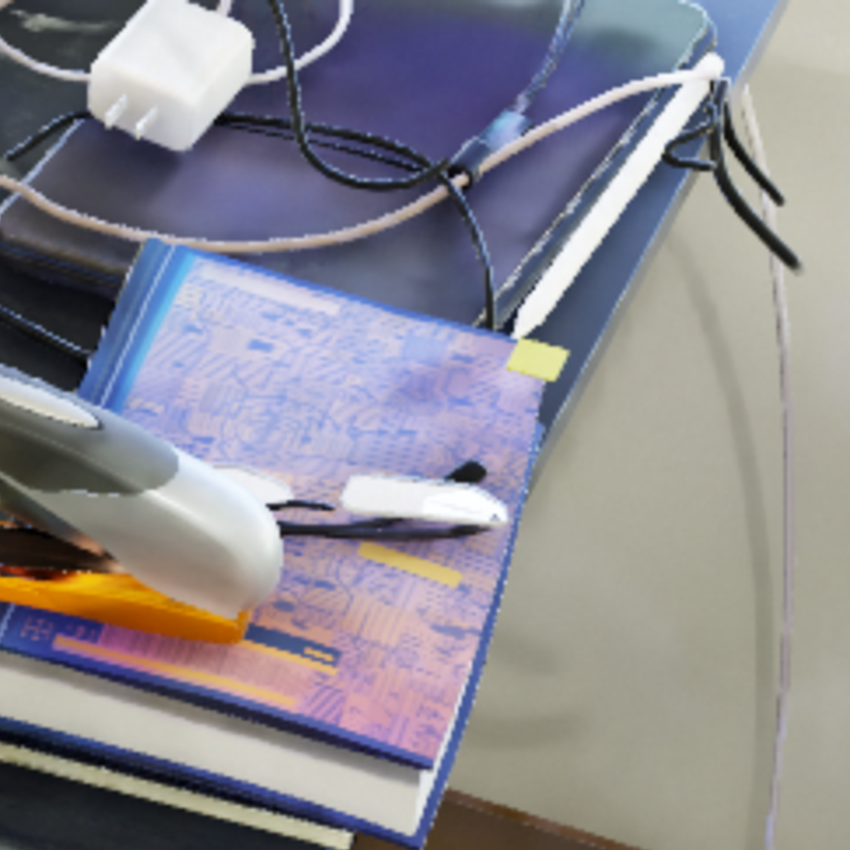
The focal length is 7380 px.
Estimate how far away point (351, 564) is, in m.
2.50
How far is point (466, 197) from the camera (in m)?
2.73
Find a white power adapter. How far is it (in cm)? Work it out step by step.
Location: (190, 54)
Endpoints: (121, 129), (219, 14)
Span in the image = sqrt((219 - 121)^2 + (129 - 14)^2) = 151 px
Actual span ≈ 5.8 cm
Distance from the camera = focal length * actual span / span in the image = 7380 * 5.8 / 151 = 283.5 cm
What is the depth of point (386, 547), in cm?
250.6
